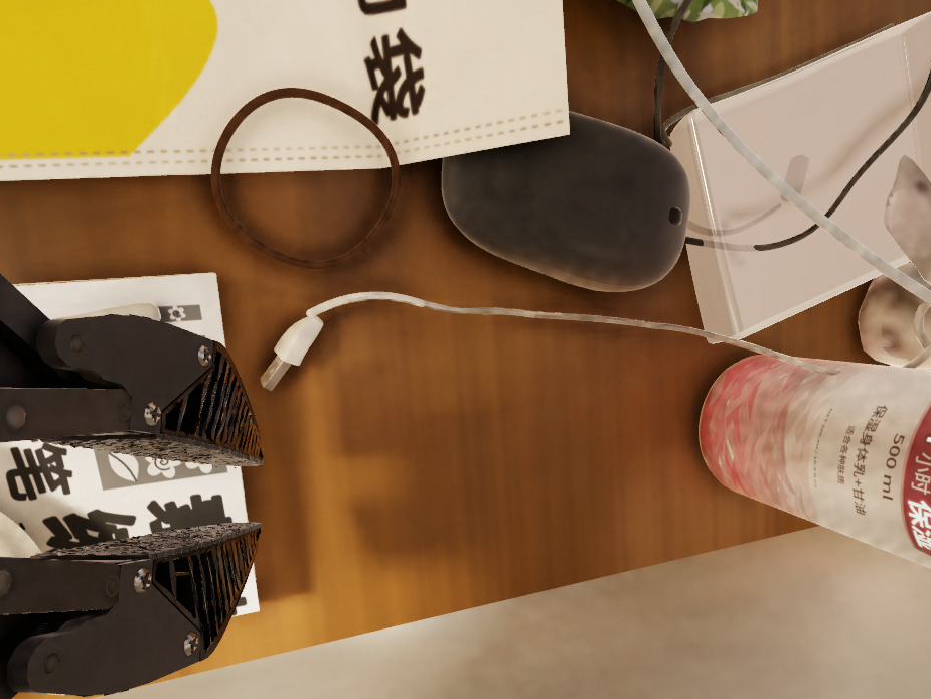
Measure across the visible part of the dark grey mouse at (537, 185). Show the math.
Real span ≈ 10.1 cm
Opposite edges: (448, 156), (686, 235)
Span in pixels = √((686 − 448)² + (235 − 156)²) = 251 px
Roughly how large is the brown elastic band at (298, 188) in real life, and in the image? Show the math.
Real span ≈ 5.9 cm
Opposite edges: (266, 254), (342, 101)
Span in pixels = √((342 − 266)² + (254 − 101)²) = 171 px
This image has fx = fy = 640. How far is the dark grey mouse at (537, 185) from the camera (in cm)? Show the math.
Distance = focal length × real span / span in pixels = 640 × 10.1 / 251 = 25.8 cm
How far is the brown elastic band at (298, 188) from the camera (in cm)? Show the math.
Distance = focal length × real span / span in pixels = 640 × 5.9 / 171 = 22.1 cm
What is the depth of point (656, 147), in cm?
24.3
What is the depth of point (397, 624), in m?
0.269
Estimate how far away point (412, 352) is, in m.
0.256
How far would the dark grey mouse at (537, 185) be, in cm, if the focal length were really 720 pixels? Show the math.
Distance = focal length × real span / span in pixels = 720 × 10.1 / 251 = 29.0 cm
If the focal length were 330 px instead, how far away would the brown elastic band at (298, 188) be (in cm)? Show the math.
Distance = focal length × real span / span in pixels = 330 × 5.9 / 171 = 11.4 cm
